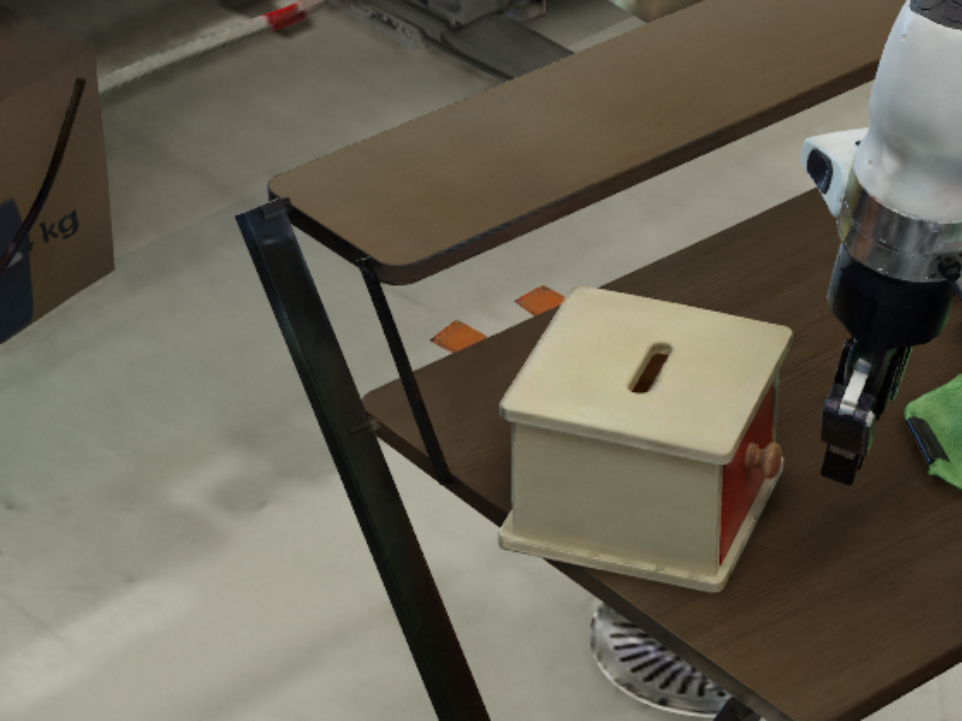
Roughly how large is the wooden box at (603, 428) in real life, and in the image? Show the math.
Actual span ≈ 18.6 cm
Edges: (499, 407), (782, 466)
Span in the image = √((782 − 499)² + (466 − 407)²) = 289 px
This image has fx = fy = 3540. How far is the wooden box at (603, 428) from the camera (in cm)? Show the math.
Depth = focal length × actual span / span in the image = 3540 × 18.6 / 289 = 227.8 cm
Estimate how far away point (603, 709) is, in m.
3.223
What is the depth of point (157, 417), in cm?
360.2
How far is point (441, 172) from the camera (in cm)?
238.5
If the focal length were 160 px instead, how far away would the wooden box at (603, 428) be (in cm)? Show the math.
Depth = focal length × actual span / span in the image = 160 × 18.6 / 289 = 10.3 cm
